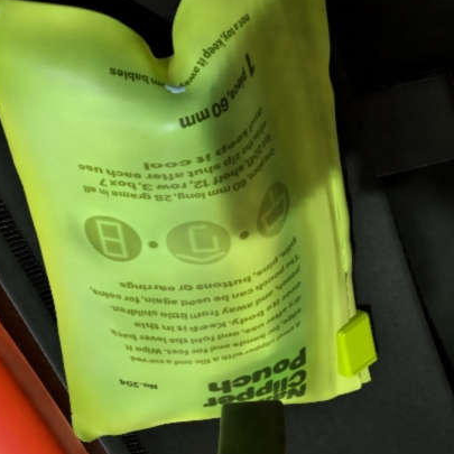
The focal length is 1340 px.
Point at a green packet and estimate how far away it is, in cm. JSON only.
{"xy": [193, 209], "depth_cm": 21.8}
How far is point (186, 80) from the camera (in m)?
0.209
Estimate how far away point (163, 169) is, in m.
0.211
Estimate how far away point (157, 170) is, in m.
0.211
